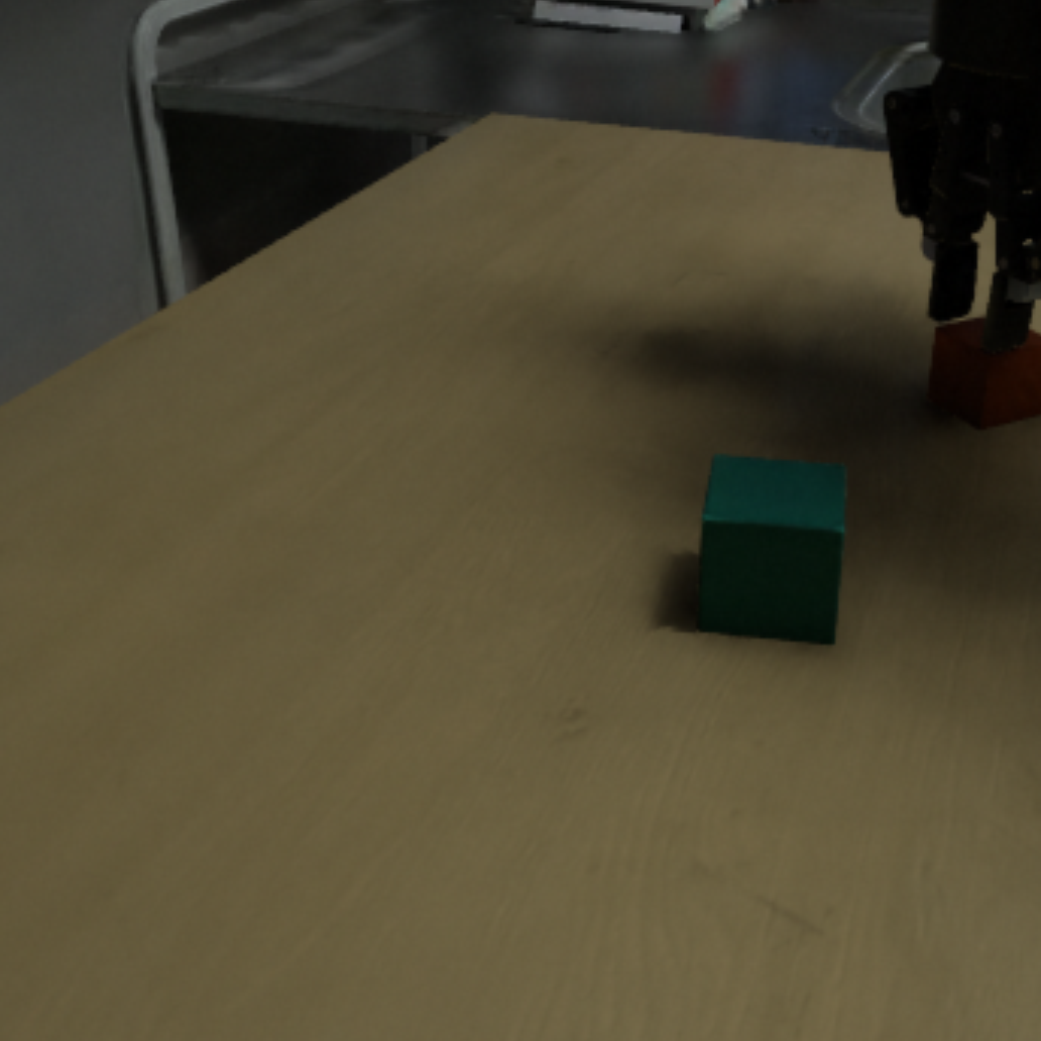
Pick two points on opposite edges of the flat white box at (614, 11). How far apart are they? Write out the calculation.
Physical size ≈ 23.0 cm
Edges: (533, 15), (747, 5)
Size in pixels = √((747 - 533)² + (15 - 5)²) = 214 px
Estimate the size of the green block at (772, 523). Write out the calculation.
Physical size ≈ 6.7 cm
Edges: (764, 637), (778, 460)
Size in pixels = √((778 - 764)² + (637 - 460)²) = 178 px
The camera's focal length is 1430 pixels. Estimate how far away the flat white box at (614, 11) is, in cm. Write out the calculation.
Depth = focal length · physical size / size in pixels = 1430 · 23.0 / 214 = 153.7 cm
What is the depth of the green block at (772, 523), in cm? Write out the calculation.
Depth = focal length · physical size / size in pixels = 1430 · 6.7 / 178 = 53.8 cm
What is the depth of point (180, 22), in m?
1.402
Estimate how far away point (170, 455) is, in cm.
66.5
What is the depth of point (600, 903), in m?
0.416
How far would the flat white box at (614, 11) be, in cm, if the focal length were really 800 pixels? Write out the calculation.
Depth = focal length · physical size / size in pixels = 800 · 23.0 / 214 = 86.0 cm
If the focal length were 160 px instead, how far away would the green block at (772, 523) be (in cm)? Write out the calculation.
Depth = focal length · physical size / size in pixels = 160 · 6.7 / 178 = 6.0 cm
